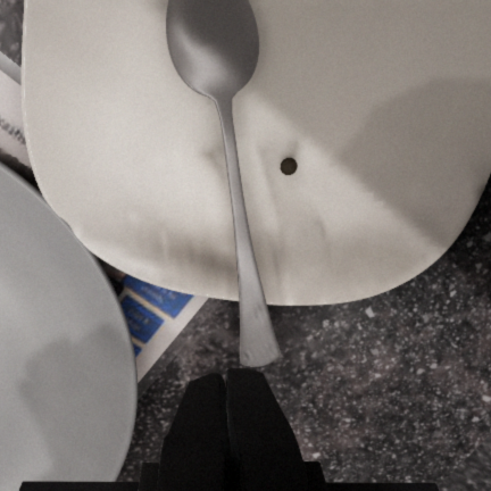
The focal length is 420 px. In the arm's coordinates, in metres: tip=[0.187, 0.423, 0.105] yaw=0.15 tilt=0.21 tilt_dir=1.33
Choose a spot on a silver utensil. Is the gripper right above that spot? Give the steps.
Silver utensil: at (210, 57)
Spot straight below the gripper: (202, 293)
Gap right in the image ≈ 0.002 m
Gap up in the image ≈ 0.111 m
Image right, in the arm's axes = (cos(yaw), sin(yaw)) = (cos(0.15), sin(0.15)) = (0.989, 0.149)
Image up, in the arm's axes = (-sin(yaw), cos(yaw)) = (-0.149, 0.989)
Move = gap right × image right + gap up × image up = 0.002 × (0.989, 0.149) + 0.111 × (-0.149, 0.989) = (-0.015, 0.110) m
Goal = tip + move = (0.187, 0.423) + (-0.015, 0.110) = (0.172, 0.533) m
Length of the move = √((-0.015)² + 0.110²) = 0.111 m
Lined up (within 0.02 m)? 0.111 ≥ 0.02, so no
